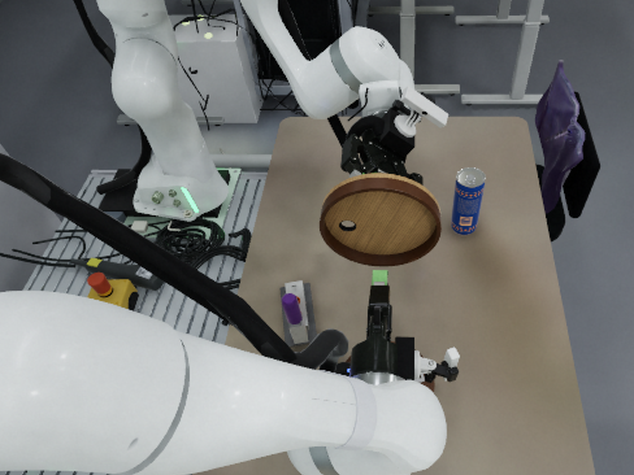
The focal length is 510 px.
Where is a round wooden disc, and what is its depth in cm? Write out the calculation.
Position in the image: (391, 208)
Edges: (319, 219), (440, 219)
Apparent size = 440 - 319 = 121 px
Actual size: about 17.0 cm
Depth = focal length * actual size / apparent size = 510 * 17.0 / 121 = 71.7 cm
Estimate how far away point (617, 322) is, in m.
1.91
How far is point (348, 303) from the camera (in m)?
0.94
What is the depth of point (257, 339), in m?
0.44
